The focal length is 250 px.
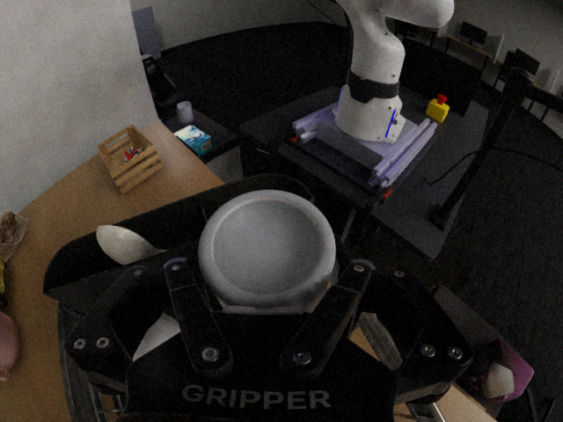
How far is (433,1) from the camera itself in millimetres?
241

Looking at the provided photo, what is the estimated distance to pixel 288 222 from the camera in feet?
0.405

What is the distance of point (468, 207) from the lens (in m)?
1.409

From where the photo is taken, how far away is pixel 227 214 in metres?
0.126

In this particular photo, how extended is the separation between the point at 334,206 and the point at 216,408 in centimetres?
80.0

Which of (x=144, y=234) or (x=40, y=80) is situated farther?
(x=40, y=80)

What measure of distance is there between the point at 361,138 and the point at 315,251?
47.8 centimetres

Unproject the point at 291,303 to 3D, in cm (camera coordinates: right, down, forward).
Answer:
(0.4, 3.9, 9.9)

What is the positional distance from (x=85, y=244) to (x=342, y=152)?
0.549 meters

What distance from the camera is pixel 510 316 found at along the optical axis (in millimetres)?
900

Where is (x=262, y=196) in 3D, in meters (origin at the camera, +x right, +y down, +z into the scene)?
(-0.010, -0.008, 0.132)

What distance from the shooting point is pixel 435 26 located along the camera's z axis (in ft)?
0.961

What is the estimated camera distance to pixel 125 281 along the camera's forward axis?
91mm

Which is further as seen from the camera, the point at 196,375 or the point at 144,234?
the point at 144,234

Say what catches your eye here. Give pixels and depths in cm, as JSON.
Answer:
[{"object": "wooden container", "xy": [139, 173], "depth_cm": 47.3}, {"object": "purple container", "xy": [497, 379], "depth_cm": 30.2}, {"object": "white spoon", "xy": [123, 245], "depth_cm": 17.3}]

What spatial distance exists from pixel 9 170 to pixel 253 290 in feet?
2.705

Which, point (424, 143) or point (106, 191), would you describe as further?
point (424, 143)

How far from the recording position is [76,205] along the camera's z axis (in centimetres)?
42.1
